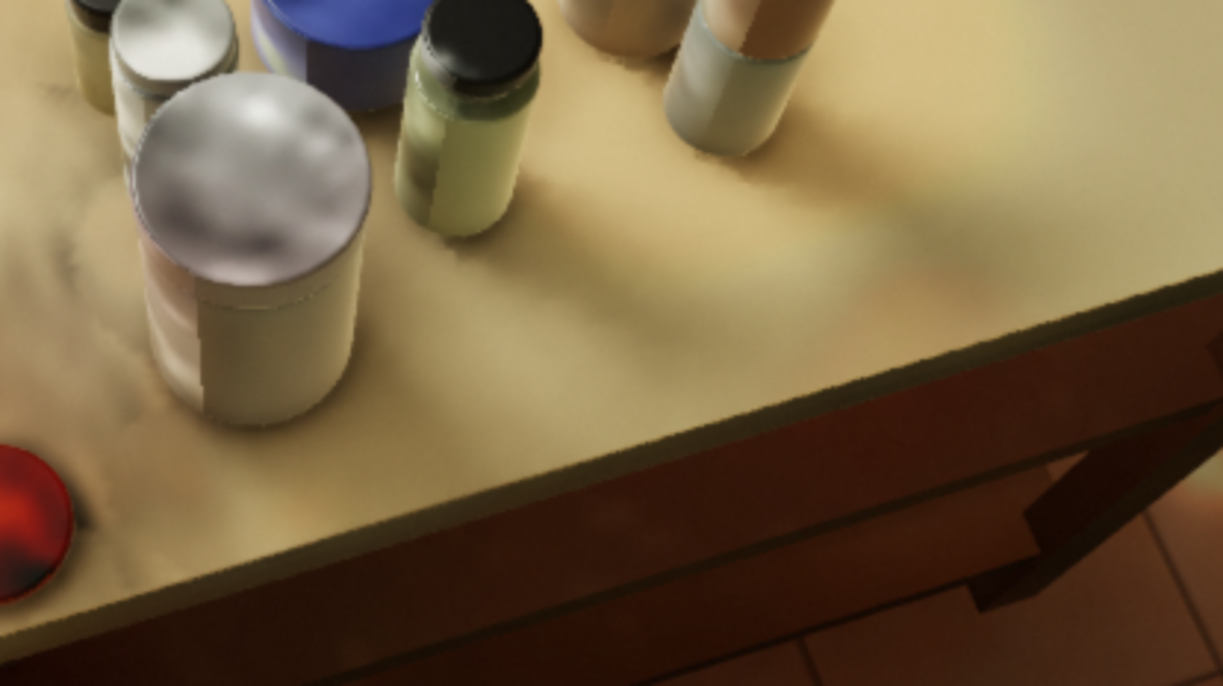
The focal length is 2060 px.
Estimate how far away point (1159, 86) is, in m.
1.01
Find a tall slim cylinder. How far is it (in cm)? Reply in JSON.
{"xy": [755, 33], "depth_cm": 88.4}
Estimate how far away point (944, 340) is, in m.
0.96
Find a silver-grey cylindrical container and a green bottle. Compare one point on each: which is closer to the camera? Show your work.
Silver-grey cylindrical container: at (266, 198), depth ≈ 79.2 cm
Green bottle: at (455, 189), depth ≈ 91.7 cm
Comparison: 79.2 < 91.7
Answer: silver-grey cylindrical container
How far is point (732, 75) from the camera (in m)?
0.92
